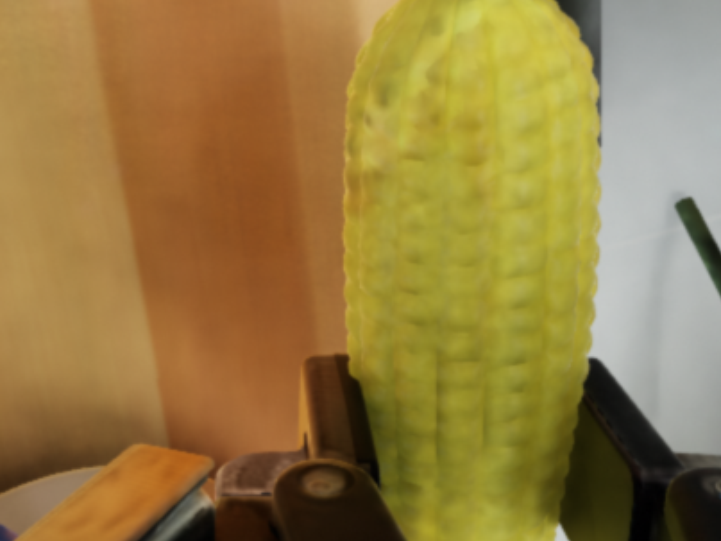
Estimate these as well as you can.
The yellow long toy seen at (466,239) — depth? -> roughly 135 mm
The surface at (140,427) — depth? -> roughly 200 mm
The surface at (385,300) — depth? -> roughly 143 mm
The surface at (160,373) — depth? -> roughly 197 mm
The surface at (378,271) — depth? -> roughly 143 mm
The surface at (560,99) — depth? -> roughly 133 mm
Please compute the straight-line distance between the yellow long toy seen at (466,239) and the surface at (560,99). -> roughly 20 mm
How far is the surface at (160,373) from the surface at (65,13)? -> roughly 66 mm
